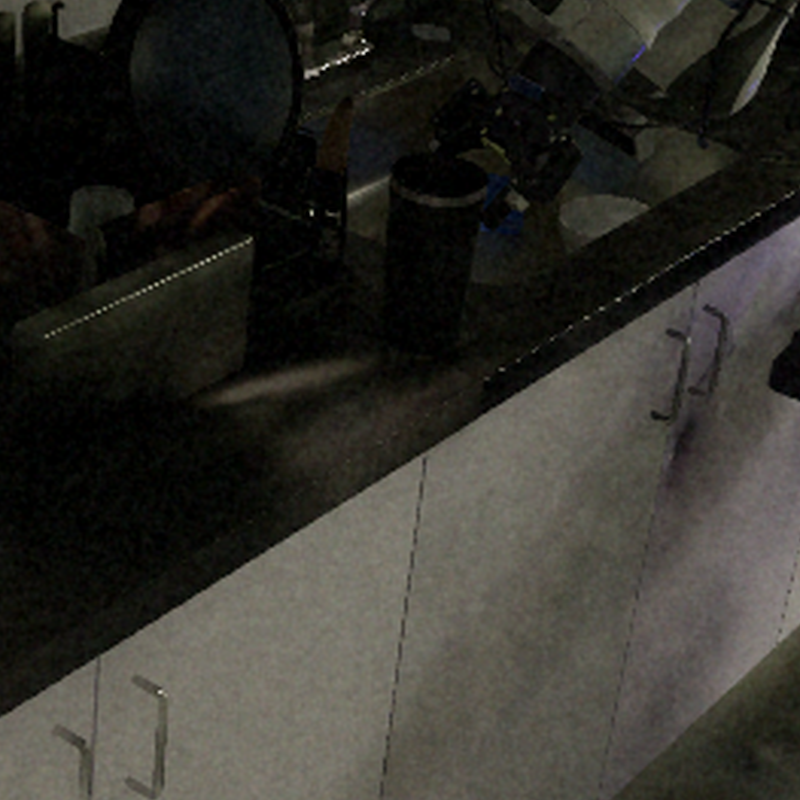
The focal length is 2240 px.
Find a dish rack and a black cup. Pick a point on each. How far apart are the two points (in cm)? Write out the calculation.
Dish rack: pixel (1, 260), depth ≈ 187.8 cm
Black cup: pixel (427, 250), depth ≈ 194.5 cm
Gap in the image plane ≈ 35.6 cm
Depth gap = 194.5 - 187.8 = 6.7 cm
Distance = sqrt(gap in the image plane^2 + depth gap^2) = sqrt(35.6^2 + 6.7^2) = 36.2 cm
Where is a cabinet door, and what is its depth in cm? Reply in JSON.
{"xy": [521, 631], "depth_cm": 228.2}
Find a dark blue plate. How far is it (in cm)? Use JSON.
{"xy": [229, 74], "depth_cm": 203.2}
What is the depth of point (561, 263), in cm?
220.6
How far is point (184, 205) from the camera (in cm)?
191.5
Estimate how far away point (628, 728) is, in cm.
265.7
